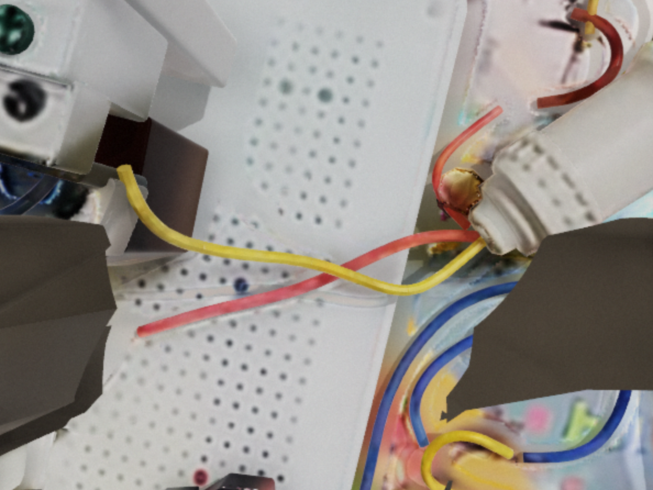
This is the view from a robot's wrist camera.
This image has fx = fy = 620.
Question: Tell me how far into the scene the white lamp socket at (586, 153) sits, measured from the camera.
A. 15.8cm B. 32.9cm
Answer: A

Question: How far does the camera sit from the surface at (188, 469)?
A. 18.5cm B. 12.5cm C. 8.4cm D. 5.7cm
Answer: A

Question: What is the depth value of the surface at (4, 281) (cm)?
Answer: 1.7cm

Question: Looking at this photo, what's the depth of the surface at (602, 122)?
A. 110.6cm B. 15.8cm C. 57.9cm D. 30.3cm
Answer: B

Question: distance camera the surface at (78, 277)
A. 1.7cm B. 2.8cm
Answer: A

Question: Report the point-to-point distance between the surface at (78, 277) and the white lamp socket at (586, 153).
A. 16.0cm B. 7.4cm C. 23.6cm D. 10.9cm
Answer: A

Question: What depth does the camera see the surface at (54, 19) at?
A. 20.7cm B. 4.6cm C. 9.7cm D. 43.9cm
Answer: C

